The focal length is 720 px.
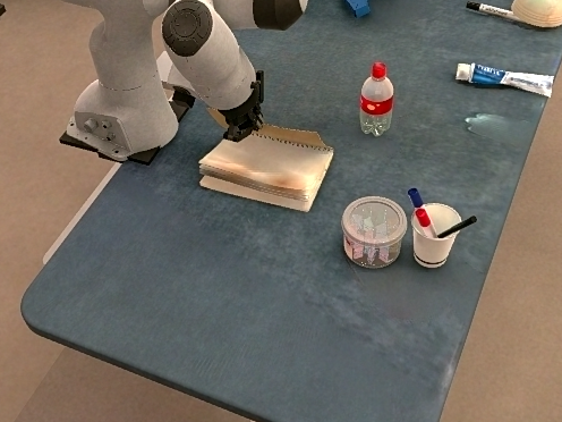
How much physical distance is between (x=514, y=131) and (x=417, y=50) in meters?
0.293

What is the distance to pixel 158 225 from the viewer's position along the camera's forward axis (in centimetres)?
122.9

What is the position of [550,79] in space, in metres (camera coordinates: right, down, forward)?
(0.513, -0.250, 1.417)

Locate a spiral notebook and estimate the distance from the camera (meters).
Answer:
(278, 162), 1.283 meters

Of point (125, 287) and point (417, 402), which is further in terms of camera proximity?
point (125, 287)

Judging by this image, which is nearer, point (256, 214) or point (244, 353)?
point (244, 353)

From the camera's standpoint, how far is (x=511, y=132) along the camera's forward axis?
1336 millimetres

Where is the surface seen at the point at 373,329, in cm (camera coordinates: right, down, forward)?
(13.6, 17.6, 107.3)

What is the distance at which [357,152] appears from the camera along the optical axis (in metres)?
1.322

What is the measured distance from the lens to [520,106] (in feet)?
4.533

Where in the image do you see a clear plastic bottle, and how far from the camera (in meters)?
(374, 101), 1.276 meters

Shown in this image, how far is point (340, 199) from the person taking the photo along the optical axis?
1249 mm

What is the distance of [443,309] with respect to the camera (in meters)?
1.091

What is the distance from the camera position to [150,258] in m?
1.182

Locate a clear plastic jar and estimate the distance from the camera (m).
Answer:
(388, 218), 1.129 m

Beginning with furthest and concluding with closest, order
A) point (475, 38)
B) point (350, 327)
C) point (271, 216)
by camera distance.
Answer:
point (475, 38) → point (271, 216) → point (350, 327)

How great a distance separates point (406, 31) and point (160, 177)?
0.637 m

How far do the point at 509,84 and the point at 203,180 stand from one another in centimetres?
61.8

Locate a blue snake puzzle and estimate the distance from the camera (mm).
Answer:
[358, 1], 1598 mm

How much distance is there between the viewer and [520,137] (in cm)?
132.5

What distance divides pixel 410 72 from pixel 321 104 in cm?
20.2
